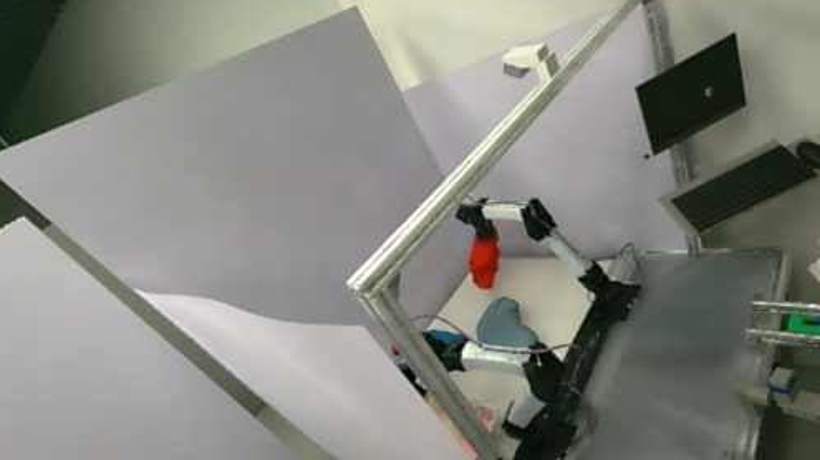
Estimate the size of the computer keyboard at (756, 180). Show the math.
Physical size ≈ 35.0 cm
Endpoints: (686, 216), (799, 159)
Size in pixels = √((799 - 686)² + (216 - 159)²) = 127 px
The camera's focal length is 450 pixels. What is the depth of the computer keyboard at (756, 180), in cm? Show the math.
Distance from the camera = focal length × physical size / size in pixels = 450 × 35.0 / 127 = 124.0 cm
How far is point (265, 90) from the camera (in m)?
1.468
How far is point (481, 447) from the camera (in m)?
0.724
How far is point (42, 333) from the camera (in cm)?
108.4
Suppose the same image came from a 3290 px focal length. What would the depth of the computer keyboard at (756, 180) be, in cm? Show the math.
Distance from the camera = focal length × physical size / size in pixels = 3290 × 35.0 / 127 = 906.7 cm
